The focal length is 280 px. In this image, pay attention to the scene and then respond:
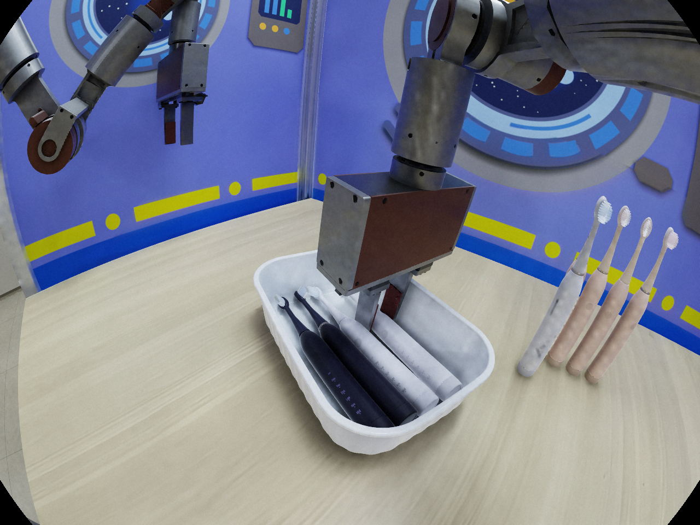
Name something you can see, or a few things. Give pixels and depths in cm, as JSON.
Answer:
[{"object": "black electric toothbrush", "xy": [340, 379], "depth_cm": 22.4}, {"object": "pink electric toothbrush", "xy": [576, 328], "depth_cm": 24.5}, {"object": "white electric toothbrush", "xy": [554, 320], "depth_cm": 22.7}]

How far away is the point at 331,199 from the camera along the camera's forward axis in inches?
7.90

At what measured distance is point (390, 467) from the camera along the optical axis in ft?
0.59

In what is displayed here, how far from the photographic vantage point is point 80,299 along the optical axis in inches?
11.64

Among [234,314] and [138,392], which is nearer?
[138,392]

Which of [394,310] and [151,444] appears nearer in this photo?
[151,444]

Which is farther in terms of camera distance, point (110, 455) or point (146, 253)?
point (146, 253)

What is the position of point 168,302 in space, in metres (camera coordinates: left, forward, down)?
(0.248, 0.331, 0.054)

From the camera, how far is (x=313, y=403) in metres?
0.20

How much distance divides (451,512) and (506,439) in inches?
3.52

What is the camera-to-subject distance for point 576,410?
0.699ft

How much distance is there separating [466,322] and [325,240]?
0.493 feet

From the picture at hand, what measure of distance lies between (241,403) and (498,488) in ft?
0.77

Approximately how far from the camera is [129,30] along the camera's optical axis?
0.23 m

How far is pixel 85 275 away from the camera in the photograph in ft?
1.15

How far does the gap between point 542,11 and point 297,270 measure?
1.105 ft

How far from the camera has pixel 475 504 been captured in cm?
14.7

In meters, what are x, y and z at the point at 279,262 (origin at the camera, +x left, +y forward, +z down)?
(0.083, 0.327, 0.000)
